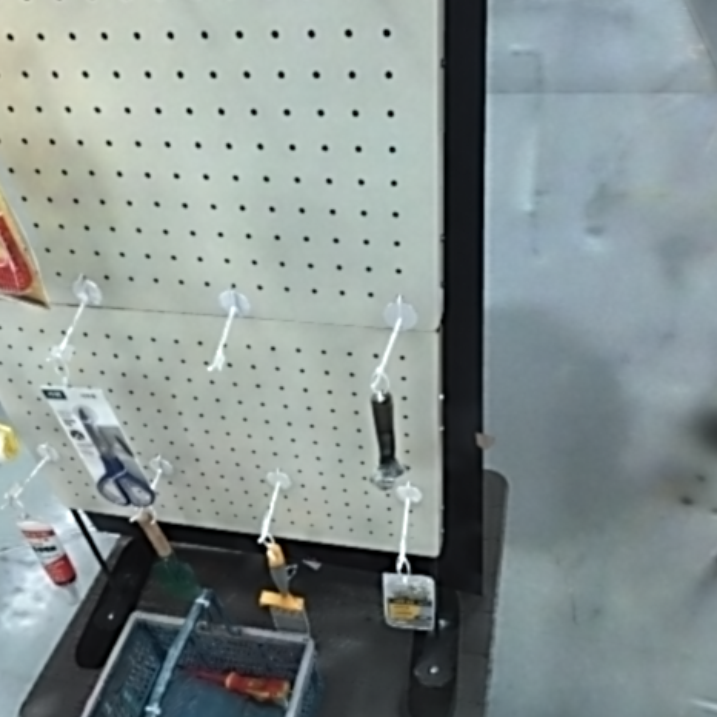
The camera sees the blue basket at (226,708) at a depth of 104.9 cm.
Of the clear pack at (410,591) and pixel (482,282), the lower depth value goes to pixel (482,282).
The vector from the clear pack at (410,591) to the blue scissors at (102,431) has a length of 42.3 cm.
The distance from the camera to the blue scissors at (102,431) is 77.6 cm.
